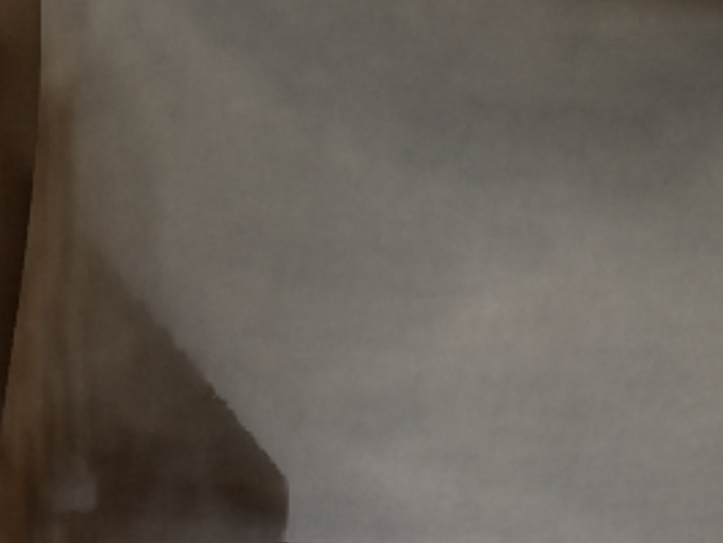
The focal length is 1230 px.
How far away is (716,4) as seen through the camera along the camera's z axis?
8.4cm

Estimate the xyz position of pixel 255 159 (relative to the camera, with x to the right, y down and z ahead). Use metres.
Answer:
(-0.007, -0.007, 0.081)

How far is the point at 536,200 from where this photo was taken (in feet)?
0.283

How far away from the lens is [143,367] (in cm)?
8.8

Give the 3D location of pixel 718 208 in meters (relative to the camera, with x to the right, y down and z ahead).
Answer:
(0.024, -0.004, 0.090)

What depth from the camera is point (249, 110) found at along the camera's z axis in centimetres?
8.0

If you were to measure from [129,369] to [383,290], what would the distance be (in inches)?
0.74

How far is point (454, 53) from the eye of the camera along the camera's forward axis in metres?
0.081

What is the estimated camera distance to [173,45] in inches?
3.03

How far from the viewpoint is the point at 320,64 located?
7.9cm

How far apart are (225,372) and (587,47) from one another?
3.3cm

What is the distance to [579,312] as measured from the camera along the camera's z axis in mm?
91

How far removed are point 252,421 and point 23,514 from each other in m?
0.021

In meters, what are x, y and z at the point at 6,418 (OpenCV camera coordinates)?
(-0.027, 0.011, 0.091)

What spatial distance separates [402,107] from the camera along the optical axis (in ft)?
0.267

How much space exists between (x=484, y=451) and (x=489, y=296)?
13 mm
